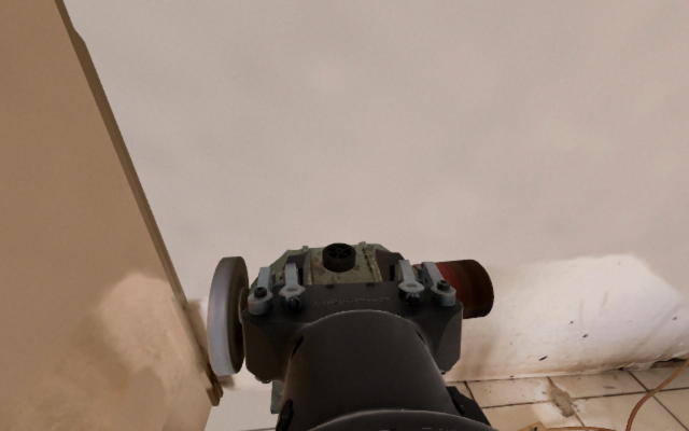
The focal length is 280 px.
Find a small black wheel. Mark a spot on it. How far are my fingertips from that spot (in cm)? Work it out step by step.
Where the fingertips would meet: pixel (342, 252), depth ≈ 23.4 cm
Small black wheel: pixel (342, 261), depth ≈ 31.7 cm
Forward = object depth − fingertip depth = 31.7 − 23.4 = 8.3 cm
Right of the fingertips ≈ 0.0 cm
Down from the fingertips ≈ 2.1 cm
Total distance = √(forward² + right² + down²) = √(8.3² + 0.0² + 2.1²) = 8.6 cm
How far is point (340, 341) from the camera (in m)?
0.076
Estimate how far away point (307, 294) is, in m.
0.129
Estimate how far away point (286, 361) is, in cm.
9.6
